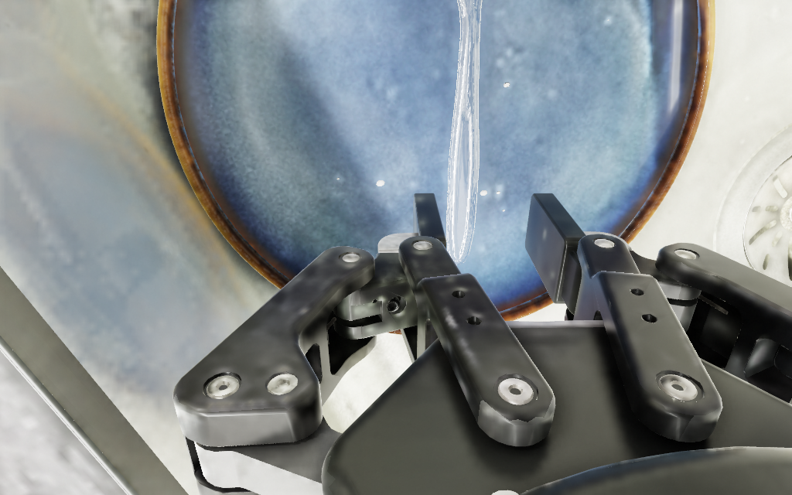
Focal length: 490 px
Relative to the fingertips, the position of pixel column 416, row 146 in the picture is higher.
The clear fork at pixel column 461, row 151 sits 0.045 m from the gripper's fingertips.
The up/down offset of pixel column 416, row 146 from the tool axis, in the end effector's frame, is 0.011 m up.
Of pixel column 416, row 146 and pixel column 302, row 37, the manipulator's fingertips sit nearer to pixel column 416, row 146.
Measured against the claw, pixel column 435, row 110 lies left.
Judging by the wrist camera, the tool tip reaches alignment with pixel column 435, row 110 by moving up.
